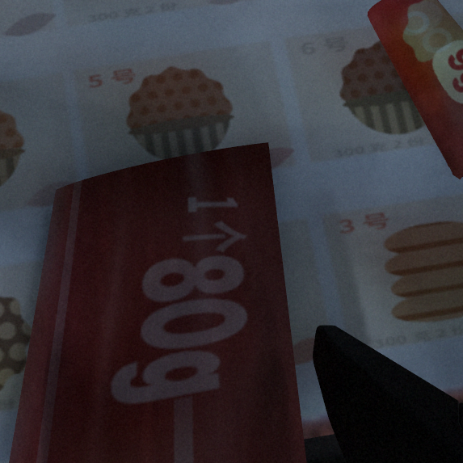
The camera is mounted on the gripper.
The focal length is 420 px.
How far across, left or right, is point 128,2 from the jaws? Answer: 11 millimeters to the left
aim check on point 243,249, tolerance 20 millimeters Answer: no
offset fingertips→point 108,3, gripper frame, all three axes Answer: 19 millimeters to the left / 89 millimeters up / 105 millimeters forward
